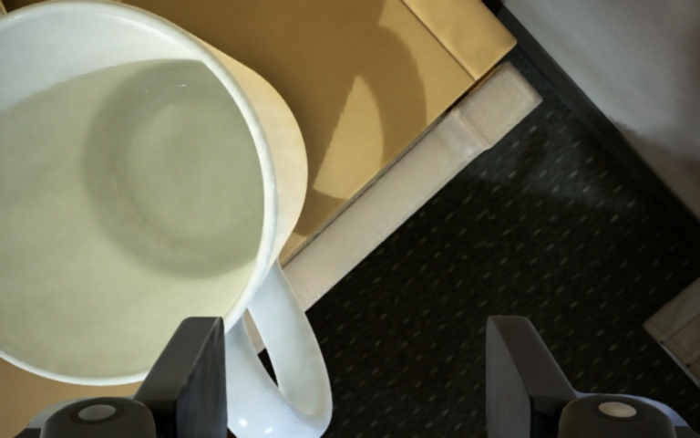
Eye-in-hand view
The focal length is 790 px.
**Question:** What is the distance between the camera and point <441, 308>?
**Answer:** roughly 1025 millimetres

**Question:** How far off is point <576, 97> from whoever took this picture?
**Answer:** roughly 900 millimetres

**Question:** How far is point <325, 72> from me, looking through this camera?
**Answer:** roughly 275 millimetres

**Question:** Out of point <298, 383> and point <190, 7>, which one is the farther away?
**Answer:** point <190, 7>

